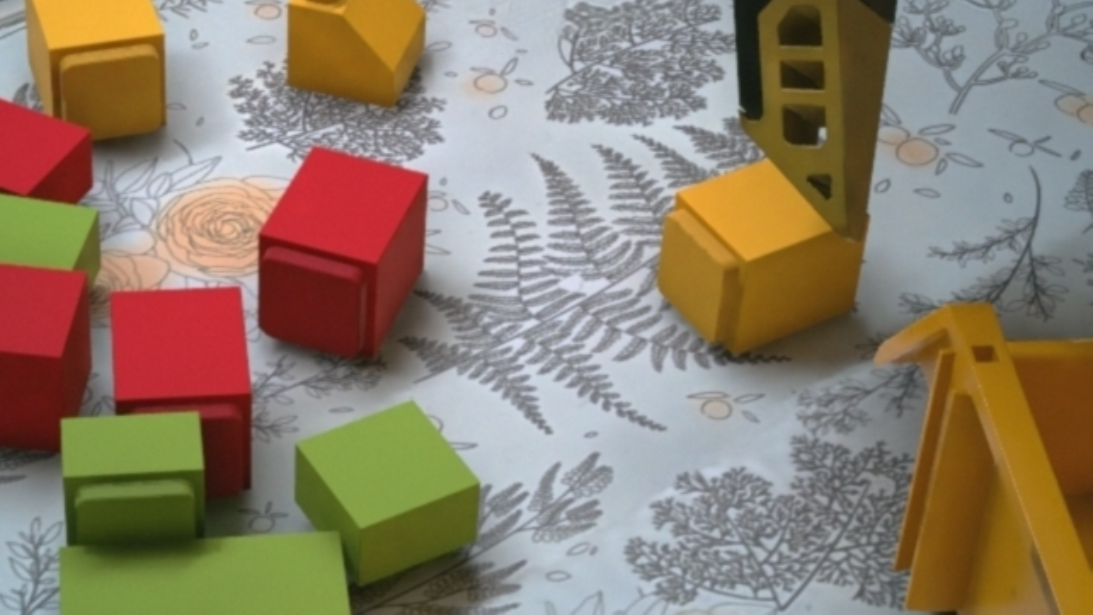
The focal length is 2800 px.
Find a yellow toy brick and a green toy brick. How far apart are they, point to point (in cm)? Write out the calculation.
Yellow toy brick: at (99, 46), depth: about 75.3 cm
Green toy brick: at (409, 491), depth: about 63.8 cm
Gap in the image plane: about 13.8 cm
Depth gap = 75.3 - 63.8 = 11.5 cm
Total distance = sqrt(gap in the image plane^2 + depth gap^2) = sqrt(13.8^2 + 11.5^2) = 18.0 cm
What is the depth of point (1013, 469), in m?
0.574
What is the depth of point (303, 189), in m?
0.708
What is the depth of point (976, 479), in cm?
61.5
